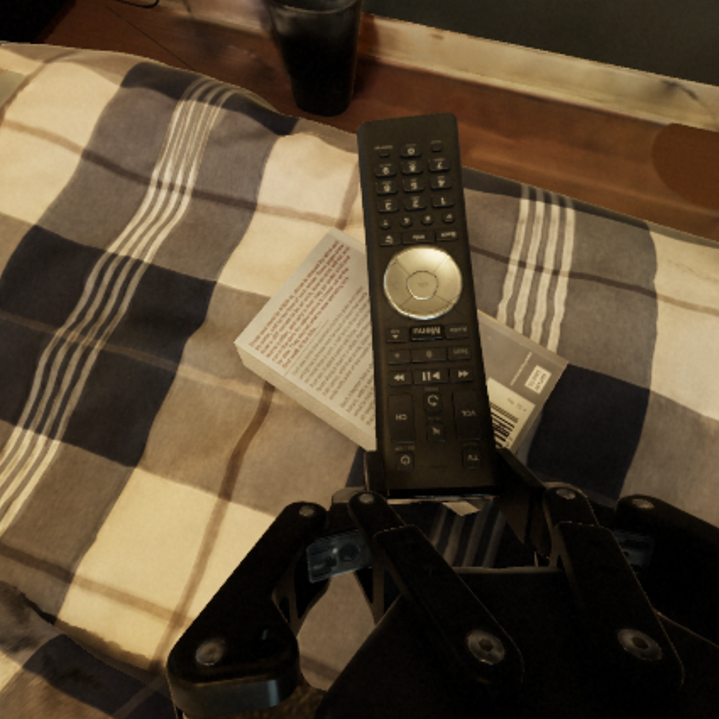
The black remote control: how wide in centimetres? Just the number.
Answer: 4.7
Work out how far the black remote control is from the camera's viewpoint. Give it in centimetres. Just the number.
Answer: 16.1
